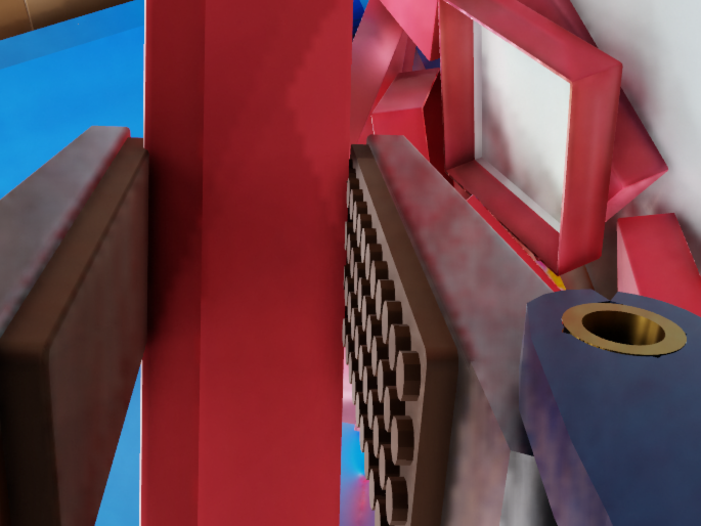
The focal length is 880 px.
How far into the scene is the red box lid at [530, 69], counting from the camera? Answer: 35.9 centimetres
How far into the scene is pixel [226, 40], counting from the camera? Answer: 9.3 centimetres
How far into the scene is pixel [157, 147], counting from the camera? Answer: 9.4 centimetres
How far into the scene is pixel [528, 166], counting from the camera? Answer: 38.9 centimetres
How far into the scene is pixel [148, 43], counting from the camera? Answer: 9.3 centimetres
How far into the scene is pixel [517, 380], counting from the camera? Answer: 4.8 centimetres
